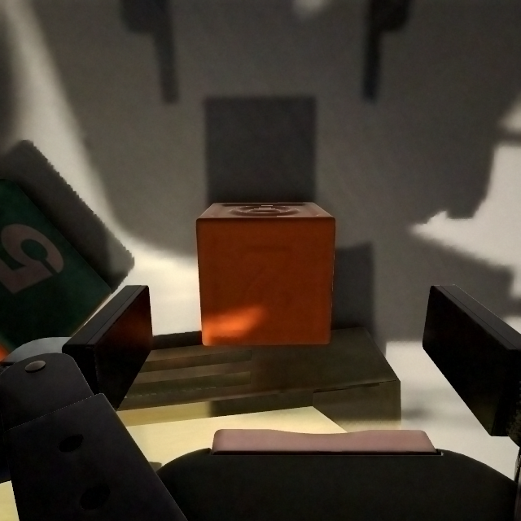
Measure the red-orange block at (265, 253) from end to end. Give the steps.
Actual span ~ 6.6 cm
Endpoints: (265, 202), (265, 344)
Apparent span = 344 - 202 = 142 px
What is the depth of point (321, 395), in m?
0.155
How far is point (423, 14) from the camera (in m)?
0.163
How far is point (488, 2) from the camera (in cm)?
16.2
